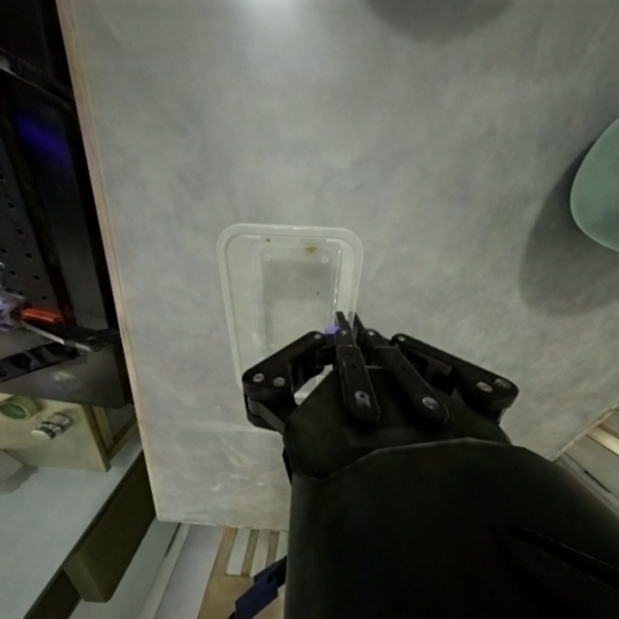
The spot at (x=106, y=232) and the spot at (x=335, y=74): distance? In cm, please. 25.4 cm
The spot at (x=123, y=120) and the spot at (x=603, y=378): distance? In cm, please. 65.0 cm
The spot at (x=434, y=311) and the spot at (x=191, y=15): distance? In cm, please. 33.3 cm
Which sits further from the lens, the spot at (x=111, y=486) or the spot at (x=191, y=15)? the spot at (x=111, y=486)
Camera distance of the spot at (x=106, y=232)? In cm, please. 18.7 cm
